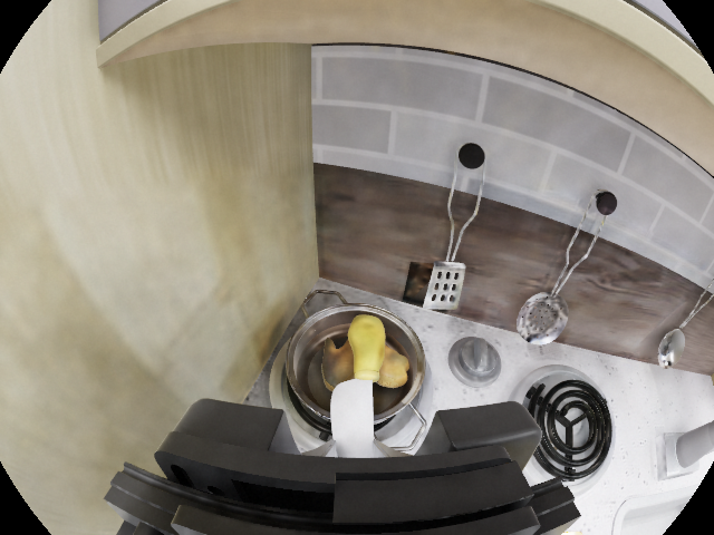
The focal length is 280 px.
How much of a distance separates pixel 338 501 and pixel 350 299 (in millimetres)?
259

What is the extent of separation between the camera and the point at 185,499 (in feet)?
0.09

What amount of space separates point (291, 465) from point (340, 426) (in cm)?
12.8

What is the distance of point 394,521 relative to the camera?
0.083ft

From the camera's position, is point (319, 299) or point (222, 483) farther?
point (319, 299)

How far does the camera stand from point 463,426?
42 millimetres

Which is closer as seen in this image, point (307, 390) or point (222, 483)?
point (222, 483)

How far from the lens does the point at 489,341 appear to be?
251 mm

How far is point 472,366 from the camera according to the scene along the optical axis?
218mm

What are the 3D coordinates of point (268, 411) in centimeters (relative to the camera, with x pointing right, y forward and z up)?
(-1.6, 4.5, -2.7)

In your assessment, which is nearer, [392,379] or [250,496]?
[250,496]

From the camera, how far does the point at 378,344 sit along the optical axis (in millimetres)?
189

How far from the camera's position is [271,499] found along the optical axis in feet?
0.12

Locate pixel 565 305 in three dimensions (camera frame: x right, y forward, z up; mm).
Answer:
(188, 203, -35)

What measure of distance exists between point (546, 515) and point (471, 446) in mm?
20

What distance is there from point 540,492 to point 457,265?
20.3cm

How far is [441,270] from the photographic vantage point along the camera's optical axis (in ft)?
0.74

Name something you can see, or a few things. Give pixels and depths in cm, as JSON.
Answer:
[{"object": "silver round skimmer", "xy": [541, 340], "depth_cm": 21.8}, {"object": "silver ladle", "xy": [663, 349], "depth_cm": 17.2}, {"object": "stove knob", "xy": [473, 358], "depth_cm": 22.4}, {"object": "silver slotted spatula", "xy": [444, 265], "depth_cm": 22.4}, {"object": "white utensil", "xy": [360, 333], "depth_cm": 19.6}]
